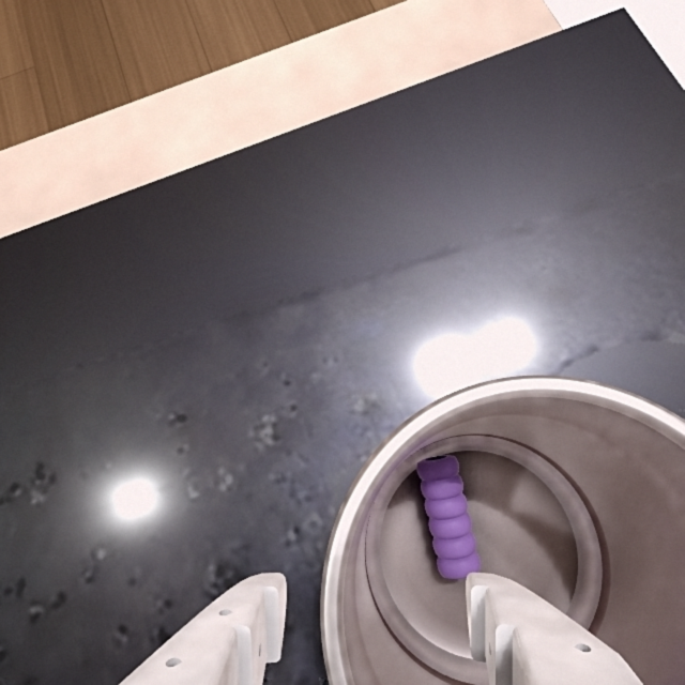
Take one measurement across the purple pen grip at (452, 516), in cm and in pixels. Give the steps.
Physical span ≈ 1.3 cm
Opposite edges: (429, 521), (467, 513)
Span in the image = sqrt((467 - 429)^2 + (521 - 513)^2) = 39 px
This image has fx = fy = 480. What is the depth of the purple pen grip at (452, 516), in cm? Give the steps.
Depth = focal length * physical span / span in the image = 480 * 1.3 / 39 = 16.0 cm
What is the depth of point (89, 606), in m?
0.186
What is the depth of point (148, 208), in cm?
23.4
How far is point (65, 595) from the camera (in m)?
0.188
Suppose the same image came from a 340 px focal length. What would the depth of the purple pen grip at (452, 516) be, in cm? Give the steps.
Depth = focal length * physical span / span in the image = 340 * 1.3 / 39 = 11.3 cm
